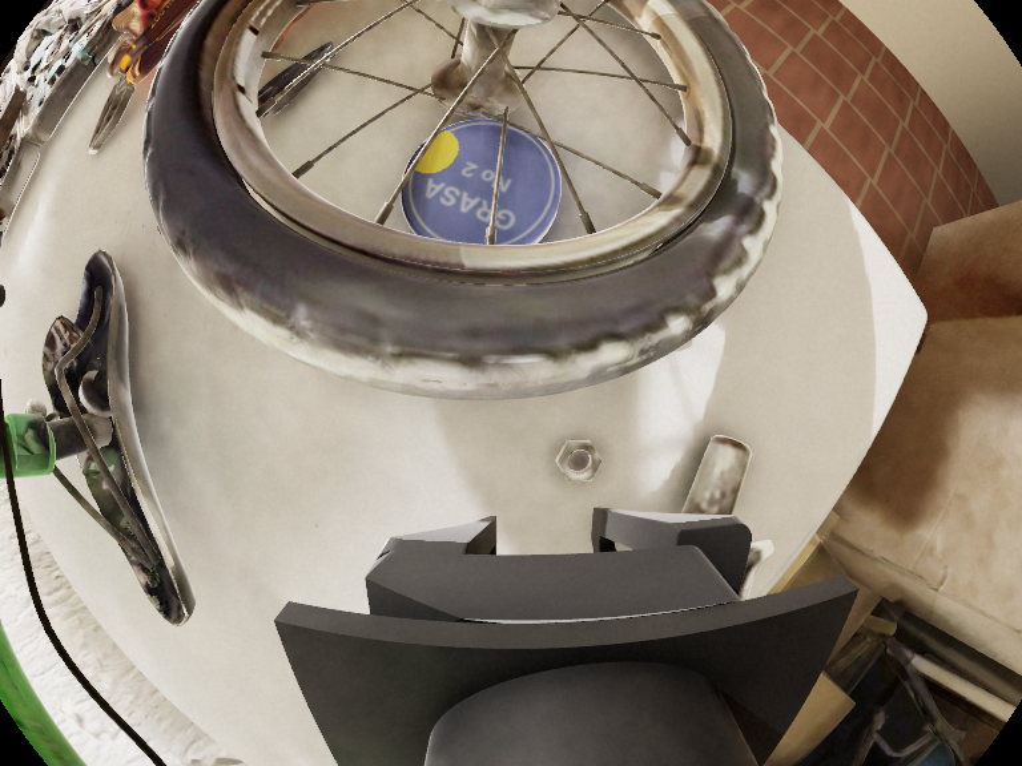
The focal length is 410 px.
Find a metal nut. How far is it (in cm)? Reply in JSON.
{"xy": [582, 476], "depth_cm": 18.4}
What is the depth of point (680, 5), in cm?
14.3
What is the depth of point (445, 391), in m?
0.12
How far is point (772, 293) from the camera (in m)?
0.19
